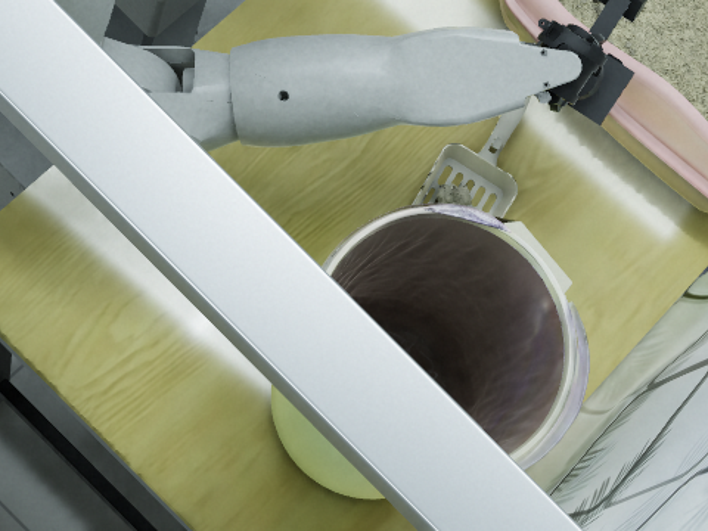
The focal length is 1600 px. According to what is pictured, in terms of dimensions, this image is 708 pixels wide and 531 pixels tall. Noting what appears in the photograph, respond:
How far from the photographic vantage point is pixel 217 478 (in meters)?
1.72

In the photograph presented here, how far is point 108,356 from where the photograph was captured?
67.88 inches

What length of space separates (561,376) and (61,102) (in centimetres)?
71.5

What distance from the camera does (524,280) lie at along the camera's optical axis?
1.56 m

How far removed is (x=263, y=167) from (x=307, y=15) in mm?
197

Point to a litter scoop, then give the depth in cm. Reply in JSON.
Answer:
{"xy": [466, 162], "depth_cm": 186.5}

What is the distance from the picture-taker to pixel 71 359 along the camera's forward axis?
1715 mm

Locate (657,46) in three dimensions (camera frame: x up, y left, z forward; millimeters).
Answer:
(266, -368, 1941)

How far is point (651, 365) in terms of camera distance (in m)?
1.78

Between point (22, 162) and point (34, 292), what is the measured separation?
61.3 centimetres

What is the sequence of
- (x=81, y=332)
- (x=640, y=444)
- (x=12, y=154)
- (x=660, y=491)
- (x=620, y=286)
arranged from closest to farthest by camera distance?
(x=660, y=491), (x=640, y=444), (x=81, y=332), (x=620, y=286), (x=12, y=154)

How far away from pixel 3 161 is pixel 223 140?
83.2cm

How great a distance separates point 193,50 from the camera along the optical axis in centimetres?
155.1

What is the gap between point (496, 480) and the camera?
0.93m

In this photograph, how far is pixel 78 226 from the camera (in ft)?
5.75

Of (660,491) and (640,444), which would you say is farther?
(640,444)

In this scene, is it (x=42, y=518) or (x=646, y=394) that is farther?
(x=42, y=518)

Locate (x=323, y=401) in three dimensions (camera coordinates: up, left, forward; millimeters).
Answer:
(-78, 17, 915)
